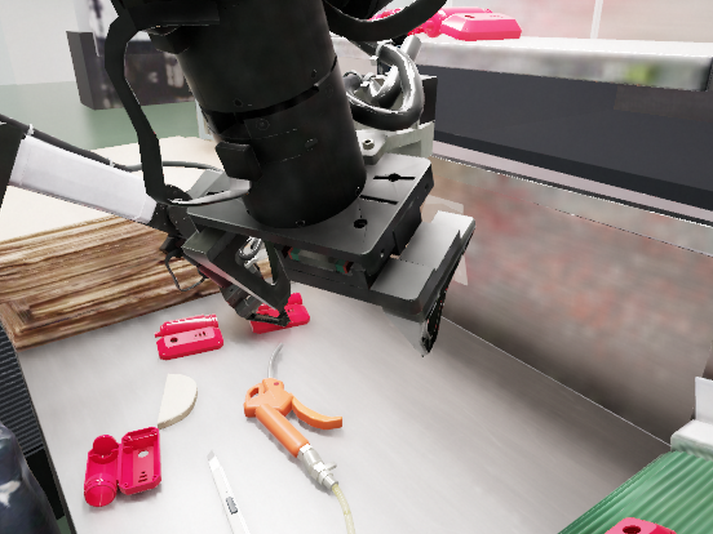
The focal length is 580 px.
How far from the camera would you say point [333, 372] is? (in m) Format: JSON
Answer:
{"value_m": 0.796}
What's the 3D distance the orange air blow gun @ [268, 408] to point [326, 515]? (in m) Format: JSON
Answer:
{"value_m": 0.162}
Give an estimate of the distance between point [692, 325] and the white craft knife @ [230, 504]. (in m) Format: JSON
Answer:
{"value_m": 0.506}
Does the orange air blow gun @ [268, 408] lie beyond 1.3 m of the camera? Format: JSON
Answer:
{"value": false}
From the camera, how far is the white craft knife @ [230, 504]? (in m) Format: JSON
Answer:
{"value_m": 0.567}
